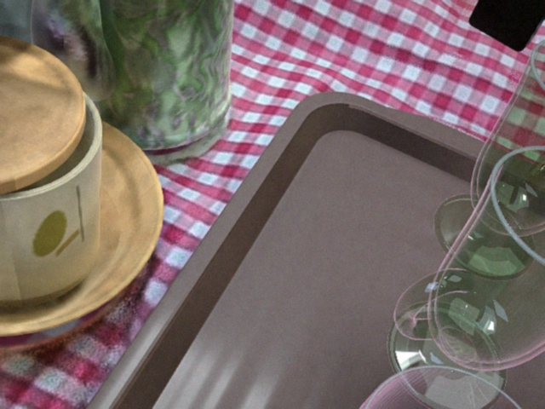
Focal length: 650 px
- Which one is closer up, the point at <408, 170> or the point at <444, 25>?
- The point at <408, 170>.
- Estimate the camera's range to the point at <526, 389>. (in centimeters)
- 37.2cm.
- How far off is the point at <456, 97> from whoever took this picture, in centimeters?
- 52.5cm.
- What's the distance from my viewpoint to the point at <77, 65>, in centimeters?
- 35.0cm.
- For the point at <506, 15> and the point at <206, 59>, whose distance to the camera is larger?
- The point at <206, 59>.
